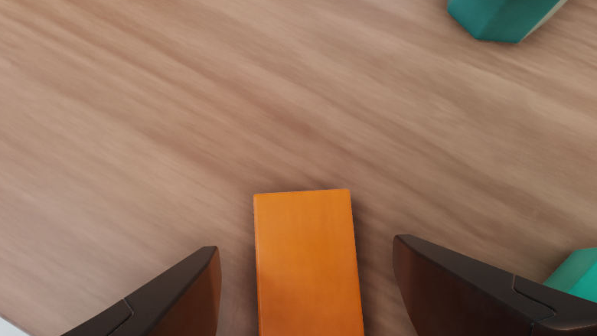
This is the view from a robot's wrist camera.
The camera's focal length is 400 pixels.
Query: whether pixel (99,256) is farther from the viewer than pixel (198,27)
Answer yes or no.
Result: No.
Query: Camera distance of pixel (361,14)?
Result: 14.9 cm.
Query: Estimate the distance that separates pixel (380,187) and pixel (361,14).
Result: 6.4 cm.
